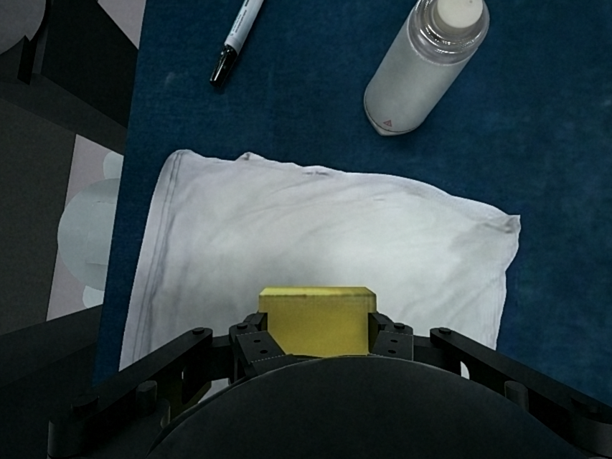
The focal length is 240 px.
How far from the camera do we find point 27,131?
98.7 centimetres

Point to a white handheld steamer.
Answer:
[418,54]

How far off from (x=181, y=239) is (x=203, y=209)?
0.133ft

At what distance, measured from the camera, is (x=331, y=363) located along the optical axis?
0.098 ft

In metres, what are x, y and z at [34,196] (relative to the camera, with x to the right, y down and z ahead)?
(-1.125, -0.134, 0.973)

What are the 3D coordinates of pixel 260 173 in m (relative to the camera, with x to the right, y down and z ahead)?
(-0.050, -0.061, 0.259)

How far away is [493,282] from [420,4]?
0.262 meters

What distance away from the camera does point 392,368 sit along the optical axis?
0.029 metres

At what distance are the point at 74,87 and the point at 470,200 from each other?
0.510 meters

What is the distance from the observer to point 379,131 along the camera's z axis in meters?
0.262

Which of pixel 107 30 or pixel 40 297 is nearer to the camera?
pixel 107 30

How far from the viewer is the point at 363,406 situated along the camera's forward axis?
0.022m

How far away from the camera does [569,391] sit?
6.4cm

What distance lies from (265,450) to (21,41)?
0.452 meters

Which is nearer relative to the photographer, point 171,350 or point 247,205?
point 171,350

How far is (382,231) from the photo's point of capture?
25.6 centimetres

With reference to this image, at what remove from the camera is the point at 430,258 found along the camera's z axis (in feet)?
0.837

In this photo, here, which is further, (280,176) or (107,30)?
(107,30)
